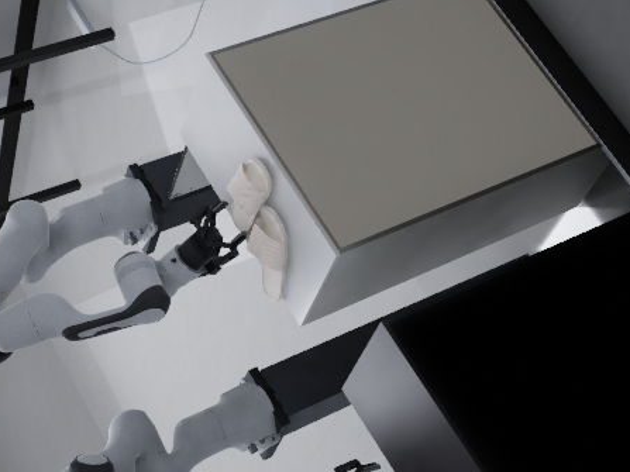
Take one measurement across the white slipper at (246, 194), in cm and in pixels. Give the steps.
Actual size ≈ 9.3 cm
Endpoints: (229, 184), (263, 204)
Size in pixels = sqrt((263 - 229)^2 + (204 - 184)^2) = 39 px
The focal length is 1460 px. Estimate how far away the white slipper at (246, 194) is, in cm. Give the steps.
Depth = focal length * actual size / size in pixels = 1460 * 9.3 / 39 = 348.2 cm
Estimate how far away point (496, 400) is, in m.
3.037
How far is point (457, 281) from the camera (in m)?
4.411
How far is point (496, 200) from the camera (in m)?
3.425
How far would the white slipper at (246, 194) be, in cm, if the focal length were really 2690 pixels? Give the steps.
Depth = focal length * actual size / size in pixels = 2690 * 9.3 / 39 = 641.5 cm
